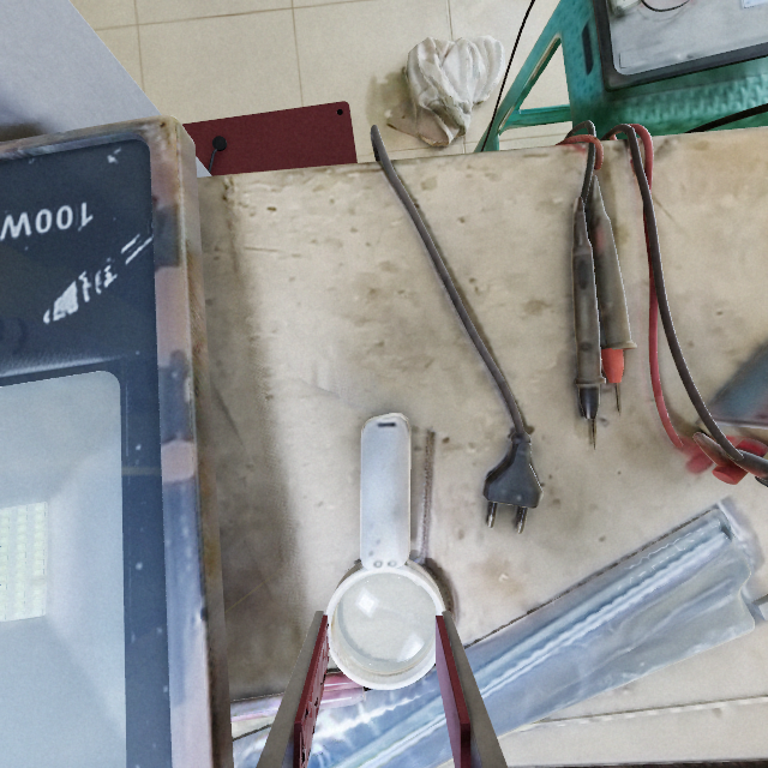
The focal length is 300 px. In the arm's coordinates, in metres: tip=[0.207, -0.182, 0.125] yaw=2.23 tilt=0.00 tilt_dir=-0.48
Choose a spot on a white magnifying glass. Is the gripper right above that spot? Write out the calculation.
White magnifying glass: pixel (382, 606)
Spot straight below the gripper: (383, 570)
Offset right in the picture ≈ -0.001 m
Offset up in the picture ≈ -0.022 m
Picture right, in the arm's axes = (cos(yaw), sin(yaw)) = (cos(2.23), sin(2.23)) = (-0.612, 0.790)
Picture up, in the arm's axes = (-sin(yaw), cos(yaw)) = (-0.790, -0.612)
Move = offset right × picture right + offset up × picture up = -0.001 × (-0.612, 0.790) + (-0.022) × (-0.790, -0.612) = (0.018, 0.013) m
Target = tip + move = (0.207, -0.182) + (0.018, 0.013) = (0.225, -0.169) m
Length of the move = √(0.018² + 0.013²) = 0.022 m
Lined up (within 0.02 m)? 0.022 ≥ 0.02, so no
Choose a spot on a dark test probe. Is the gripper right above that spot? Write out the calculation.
Dark test probe: pixel (591, 369)
Spot straight below the gripper: (383, 570)
Offset right in the picture ≈ 0.127 m
Offset up in the picture ≈ 0.119 m
Picture right, in the arm's axes = (cos(yaw), sin(yaw)) = (cos(2.23), sin(2.23)) = (-0.612, 0.790)
Picture up, in the arm's axes = (-sin(yaw), cos(yaw)) = (-0.790, -0.612)
Move = offset right × picture right + offset up × picture up = 0.127 × (-0.612, 0.790) + 0.119 × (-0.790, -0.612) = (-0.172, 0.028) m
Target = tip + move = (0.207, -0.182) + (-0.172, 0.028) = (0.035, -0.154) m
Length of the move = √((-0.172)² + 0.028²) = 0.174 m
Lined up (within 0.02 m)? 0.174 ≥ 0.02, so no
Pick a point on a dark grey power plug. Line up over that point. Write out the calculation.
Dark grey power plug: pixel (513, 479)
Spot straight below the gripper: (383, 570)
Offset right in the picture ≈ 0.077 m
Offset up in the picture ≈ 0.053 m
Picture right, in the arm's axes = (cos(yaw), sin(yaw)) = (cos(2.23), sin(2.23)) = (-0.612, 0.790)
Picture up, in the arm's axes = (-sin(yaw), cos(yaw)) = (-0.790, -0.612)
Move = offset right × picture right + offset up × picture up = 0.077 × (-0.612, 0.790) + 0.053 × (-0.790, -0.612) = (-0.089, 0.028) m
Target = tip + move = (0.207, -0.182) + (-0.089, 0.028) = (0.118, -0.154) m
Length of the move = √((-0.089)² + 0.028²) = 0.093 m
Already lined up (within 0.02 m)? 0.093 ≥ 0.02, so no
